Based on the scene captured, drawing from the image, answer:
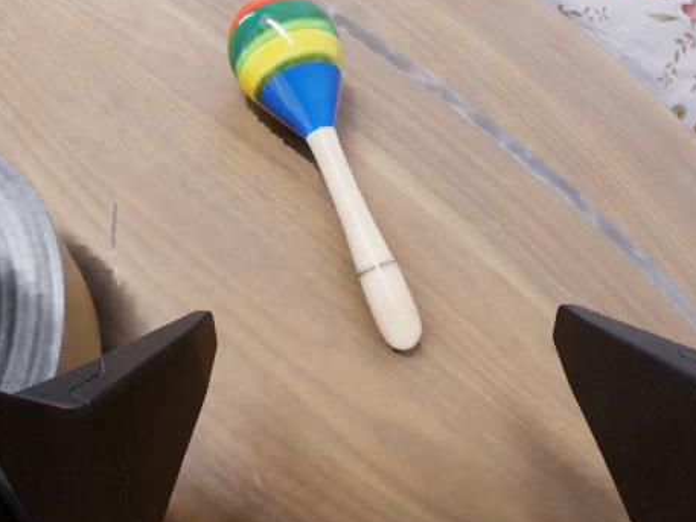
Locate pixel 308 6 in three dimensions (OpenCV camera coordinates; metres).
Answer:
(-0.018, -0.114, 0.185)

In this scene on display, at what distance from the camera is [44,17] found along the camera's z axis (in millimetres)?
211

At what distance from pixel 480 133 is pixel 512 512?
0.680ft

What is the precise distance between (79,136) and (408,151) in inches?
6.56

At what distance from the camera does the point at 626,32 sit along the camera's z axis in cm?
38.5

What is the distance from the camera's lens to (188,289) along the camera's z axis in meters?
0.172

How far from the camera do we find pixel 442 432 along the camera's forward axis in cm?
17.5

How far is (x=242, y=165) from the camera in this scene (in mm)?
204

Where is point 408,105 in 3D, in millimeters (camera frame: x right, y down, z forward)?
(35, -90, 254)

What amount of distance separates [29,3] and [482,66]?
0.313m

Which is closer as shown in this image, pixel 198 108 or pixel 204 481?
pixel 204 481

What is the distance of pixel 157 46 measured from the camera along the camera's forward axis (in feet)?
0.730

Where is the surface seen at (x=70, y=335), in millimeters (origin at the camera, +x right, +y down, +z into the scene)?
(-78, 21, 113)

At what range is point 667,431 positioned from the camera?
0.065 meters

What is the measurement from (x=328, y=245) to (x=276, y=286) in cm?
3.0

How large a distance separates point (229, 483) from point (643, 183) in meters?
0.339

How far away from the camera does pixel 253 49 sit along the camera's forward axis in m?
0.183

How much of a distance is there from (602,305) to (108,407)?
0.808 feet

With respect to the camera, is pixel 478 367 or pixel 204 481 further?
pixel 478 367

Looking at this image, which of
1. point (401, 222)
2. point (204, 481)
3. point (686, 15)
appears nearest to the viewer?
point (204, 481)

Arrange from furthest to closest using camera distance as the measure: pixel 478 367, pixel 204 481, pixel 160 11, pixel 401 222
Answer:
pixel 160 11 > pixel 401 222 > pixel 478 367 > pixel 204 481

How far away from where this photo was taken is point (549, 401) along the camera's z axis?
7.68 inches

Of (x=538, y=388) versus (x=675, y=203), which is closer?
(x=538, y=388)
